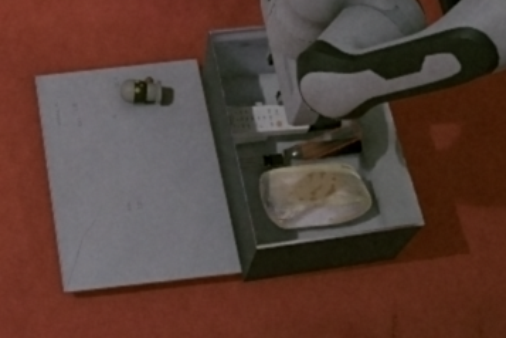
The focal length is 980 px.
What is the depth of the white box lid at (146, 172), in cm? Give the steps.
Physical size ≈ 24.7 cm
Edges: (49, 186), (218, 163)
Apparent size = √((218 − 49)² + (186 − 163)²) = 171 px
Distance from the camera = focal length × physical size / apparent size = 980 × 24.7 / 171 = 141.6 cm
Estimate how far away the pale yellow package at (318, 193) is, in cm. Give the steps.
Physical size ≈ 15.8 cm
Edges: (262, 200), (366, 189)
Apparent size = √((366 − 262)² + (200 − 189)²) = 105 px
Distance from the camera = focal length × physical size / apparent size = 980 × 15.8 / 105 = 147.5 cm
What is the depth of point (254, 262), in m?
1.331
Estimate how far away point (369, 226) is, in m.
1.461
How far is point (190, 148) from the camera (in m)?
1.447
